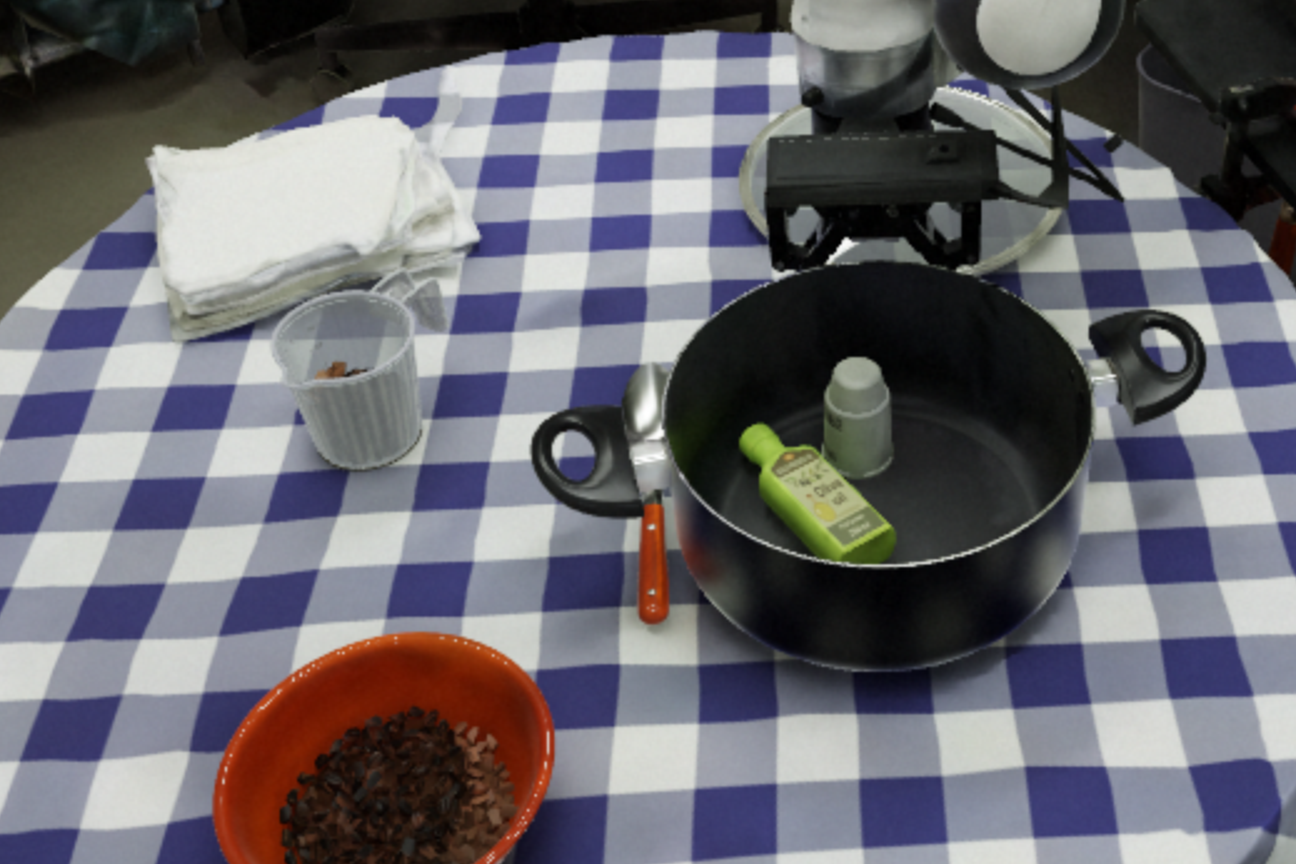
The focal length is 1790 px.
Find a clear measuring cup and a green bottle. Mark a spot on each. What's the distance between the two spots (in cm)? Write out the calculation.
Clear measuring cup: at (355, 440), depth: about 108.5 cm
Green bottle: at (840, 535), depth: about 102.9 cm
Offset across the image: about 30.0 cm
Depth offset = 108.5 - 102.9 = 5.6 cm
Distance = sqrt(offset across the image^2 + depth offset^2) = sqrt(30.0^2 + 5.6^2) = 30.5 cm
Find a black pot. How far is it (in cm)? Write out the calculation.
Pixel: (985, 360)
Edge pixels: (724, 306), (1073, 552)
Size in pixels = sqrt((1073 - 724)^2 + (552 - 306)^2) = 427 px
Physical size: about 25.7 cm
Depth = focal length * physical size / size in pixels = 1790 * 25.7 / 427 = 107.7 cm
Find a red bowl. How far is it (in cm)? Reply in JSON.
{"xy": [283, 725], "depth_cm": 91.4}
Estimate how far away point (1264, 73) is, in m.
1.450
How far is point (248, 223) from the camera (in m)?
1.230
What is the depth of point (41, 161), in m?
2.549
